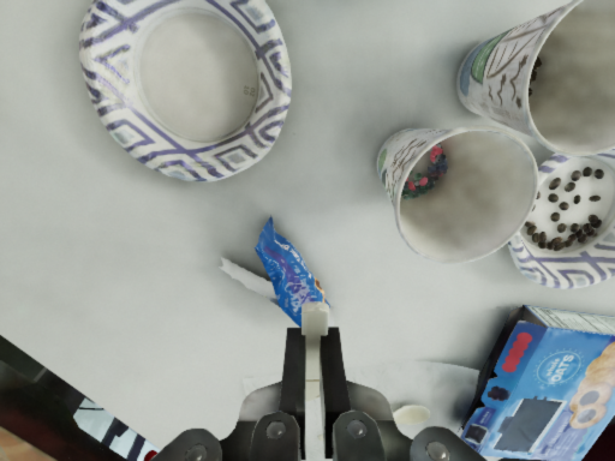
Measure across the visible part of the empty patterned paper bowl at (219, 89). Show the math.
Actual size ≈ 14.8 cm
Edge pixels: (87, 91), (290, 91)
Size in pixels = 290 − 87 = 203 px
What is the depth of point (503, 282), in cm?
37.2
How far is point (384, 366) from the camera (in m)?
0.411
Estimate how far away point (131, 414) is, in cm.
42.6
